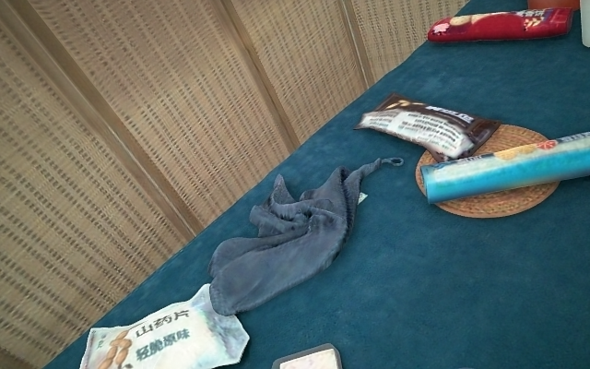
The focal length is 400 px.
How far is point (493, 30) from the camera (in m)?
0.642
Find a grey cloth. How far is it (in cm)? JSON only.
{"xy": [260, 272], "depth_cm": 47.1}
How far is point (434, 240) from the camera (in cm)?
43.1
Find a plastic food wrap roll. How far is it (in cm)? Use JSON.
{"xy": [468, 181], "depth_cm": 42.4}
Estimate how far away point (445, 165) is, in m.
0.439
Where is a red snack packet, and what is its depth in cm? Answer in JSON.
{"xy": [487, 24], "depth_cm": 64.8}
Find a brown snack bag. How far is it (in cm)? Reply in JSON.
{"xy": [462, 136], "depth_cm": 49.8}
